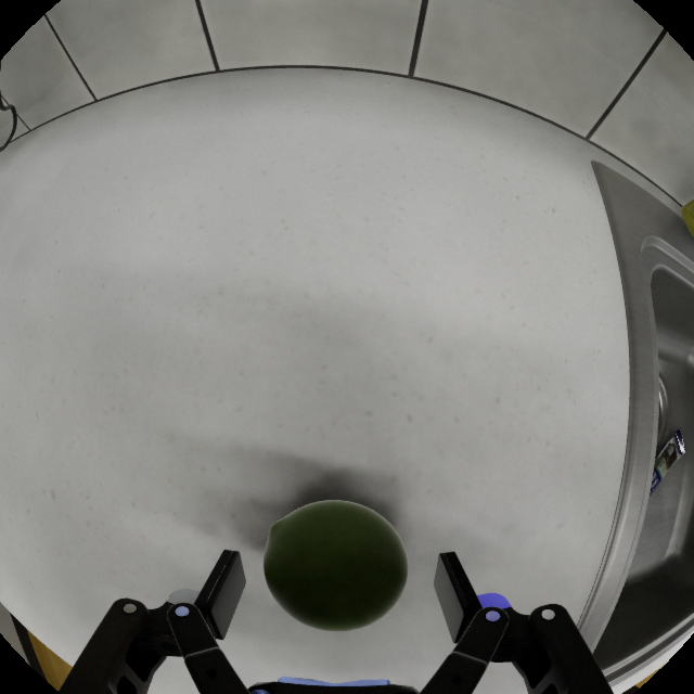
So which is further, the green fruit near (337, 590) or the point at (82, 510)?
The point at (82, 510)

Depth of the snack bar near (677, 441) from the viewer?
25.6 centimeters

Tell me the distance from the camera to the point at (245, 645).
11.7 centimeters

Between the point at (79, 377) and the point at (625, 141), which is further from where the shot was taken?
The point at (625, 141)

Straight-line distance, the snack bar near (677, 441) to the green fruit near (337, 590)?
53.0 centimeters

